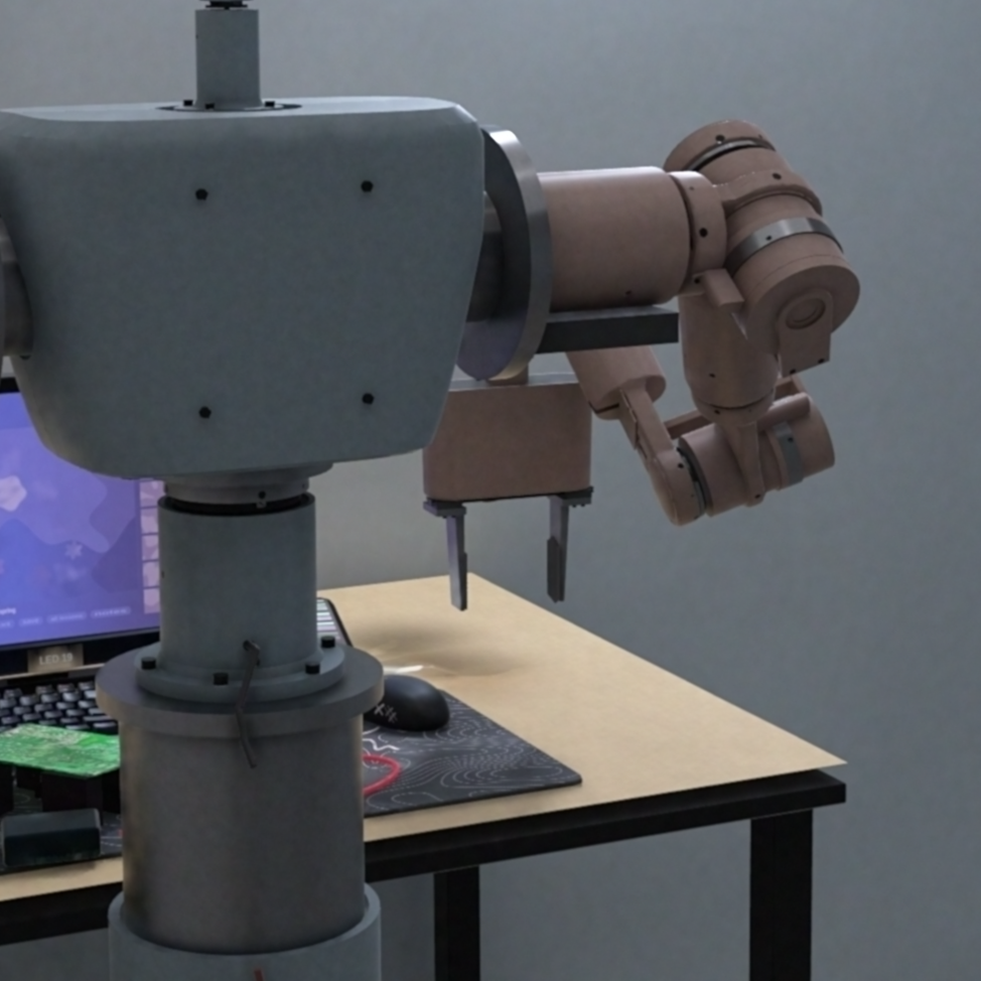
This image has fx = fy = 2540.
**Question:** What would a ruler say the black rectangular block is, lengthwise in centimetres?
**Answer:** about 7 cm

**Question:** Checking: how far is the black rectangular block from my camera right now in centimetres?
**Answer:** about 193 cm

